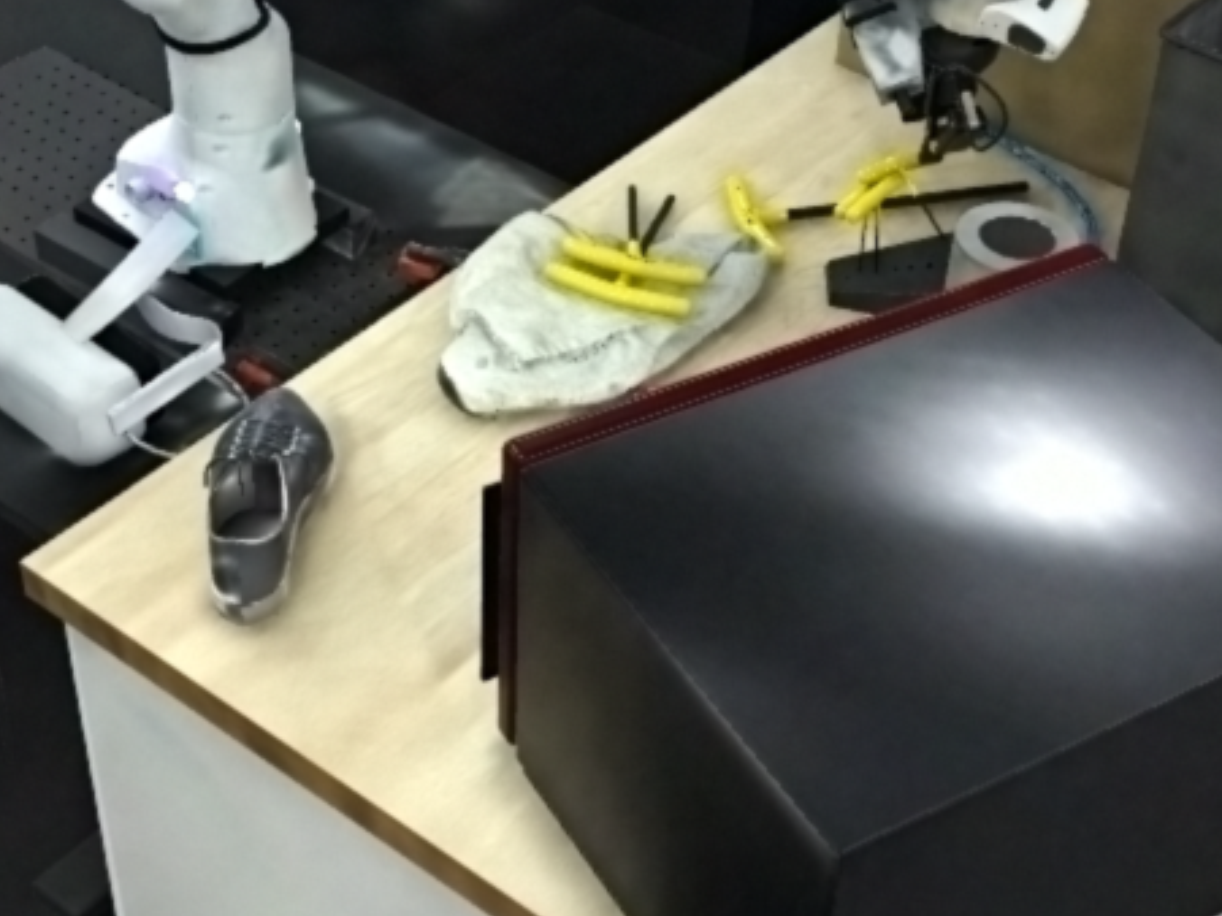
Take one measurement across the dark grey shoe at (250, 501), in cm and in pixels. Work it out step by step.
Actual span ≈ 8.2 cm
Opposite edges: (203, 483), (303, 522)
Span in pixels = √((303 − 203)² + (522 − 483)²) = 107 px
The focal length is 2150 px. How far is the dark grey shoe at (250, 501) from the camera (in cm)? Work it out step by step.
Depth = focal length × actual span / span in pixels = 2150 × 8.2 / 107 = 164.8 cm
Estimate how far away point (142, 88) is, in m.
2.374
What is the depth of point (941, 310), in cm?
143.4
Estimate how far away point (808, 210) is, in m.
1.999
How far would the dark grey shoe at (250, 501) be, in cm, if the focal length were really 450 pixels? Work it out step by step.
Depth = focal length × actual span / span in pixels = 450 × 8.2 / 107 = 34.5 cm
